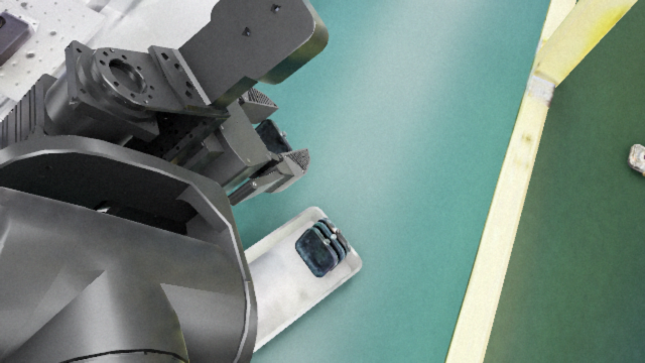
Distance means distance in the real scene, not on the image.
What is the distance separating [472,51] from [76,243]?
616 mm

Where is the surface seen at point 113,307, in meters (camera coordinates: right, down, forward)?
(-0.070, 0.042, 0.167)

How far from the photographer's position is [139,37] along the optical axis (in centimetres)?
65.7

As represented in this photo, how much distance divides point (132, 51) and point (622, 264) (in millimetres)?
570

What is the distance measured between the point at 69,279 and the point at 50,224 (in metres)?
0.020

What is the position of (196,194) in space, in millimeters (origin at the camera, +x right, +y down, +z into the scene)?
(-64, 6, 250)

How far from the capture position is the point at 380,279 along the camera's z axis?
0.522 m

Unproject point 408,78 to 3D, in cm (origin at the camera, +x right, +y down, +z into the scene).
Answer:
(11.1, -13.4, 64.3)

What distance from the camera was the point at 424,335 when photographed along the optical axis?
504mm

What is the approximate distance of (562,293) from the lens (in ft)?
1.796

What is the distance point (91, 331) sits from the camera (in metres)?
0.158

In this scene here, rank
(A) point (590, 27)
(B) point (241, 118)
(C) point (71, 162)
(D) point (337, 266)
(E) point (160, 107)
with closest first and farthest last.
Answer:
(C) point (71, 162)
(E) point (160, 107)
(B) point (241, 118)
(D) point (337, 266)
(A) point (590, 27)

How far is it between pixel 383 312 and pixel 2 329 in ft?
1.326

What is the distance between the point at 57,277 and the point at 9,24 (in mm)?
538

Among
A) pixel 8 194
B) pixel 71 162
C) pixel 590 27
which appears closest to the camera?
pixel 8 194

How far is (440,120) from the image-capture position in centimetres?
62.1

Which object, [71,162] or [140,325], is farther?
[71,162]

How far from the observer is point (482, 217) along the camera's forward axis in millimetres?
570

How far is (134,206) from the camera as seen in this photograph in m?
0.247

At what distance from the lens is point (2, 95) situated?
57.2cm

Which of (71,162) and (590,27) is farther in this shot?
(590,27)

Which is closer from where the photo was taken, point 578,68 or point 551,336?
point 551,336

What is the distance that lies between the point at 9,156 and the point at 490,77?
0.593 m
